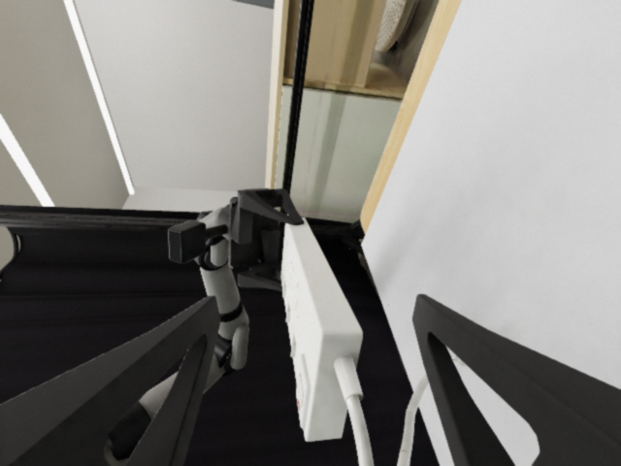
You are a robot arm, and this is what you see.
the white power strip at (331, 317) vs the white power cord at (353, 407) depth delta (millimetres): 27
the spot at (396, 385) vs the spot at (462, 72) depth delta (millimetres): 1068
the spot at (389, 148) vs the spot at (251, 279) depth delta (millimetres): 224
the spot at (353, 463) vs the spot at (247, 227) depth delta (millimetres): 778
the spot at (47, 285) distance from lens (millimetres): 1470
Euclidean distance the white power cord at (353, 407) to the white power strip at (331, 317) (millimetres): 46
